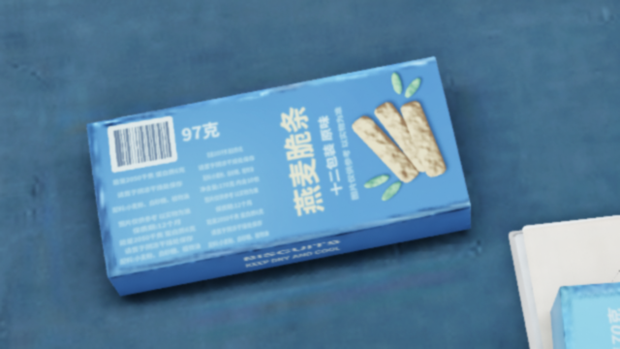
Input: The point at (578, 90): less than 35 cm from camera?
[A] Yes [B] No
Output: B
Input: how far away is the blue cookie box at (246, 214) from the camera in this shot
[A] 41.2 cm [B] 146.1 cm [C] 274.8 cm [D] 77.6 cm
Output: D
Input: How far away from the viewer does the point at (90, 168) sit?
[A] 53.8 cm [B] 128.6 cm [C] 198.9 cm [D] 83.2 cm
Output: D
Input: distance from camera to the point at (363, 117)?
[A] 79.5 cm [B] 49.4 cm [C] 127.9 cm
Output: A
